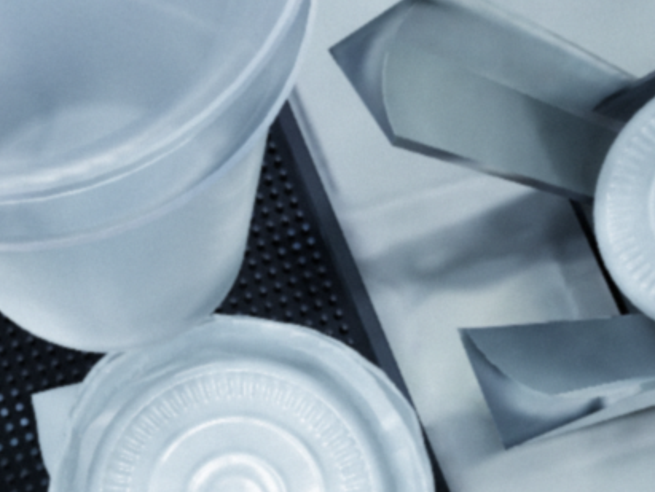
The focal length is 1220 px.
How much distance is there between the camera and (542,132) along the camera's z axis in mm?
438

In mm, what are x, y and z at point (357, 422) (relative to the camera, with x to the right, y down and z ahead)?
(10, 56, 386)

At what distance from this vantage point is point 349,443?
384 mm

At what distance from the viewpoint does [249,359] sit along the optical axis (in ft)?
1.28

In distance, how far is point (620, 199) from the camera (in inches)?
18.46

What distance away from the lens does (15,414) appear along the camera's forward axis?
1.534 ft

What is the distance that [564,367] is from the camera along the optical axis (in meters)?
0.35

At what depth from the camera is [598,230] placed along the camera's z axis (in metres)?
0.47

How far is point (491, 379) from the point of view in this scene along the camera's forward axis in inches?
12.39

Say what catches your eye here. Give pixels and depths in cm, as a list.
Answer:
- translucent shaker [118, 222]: 17.3 cm
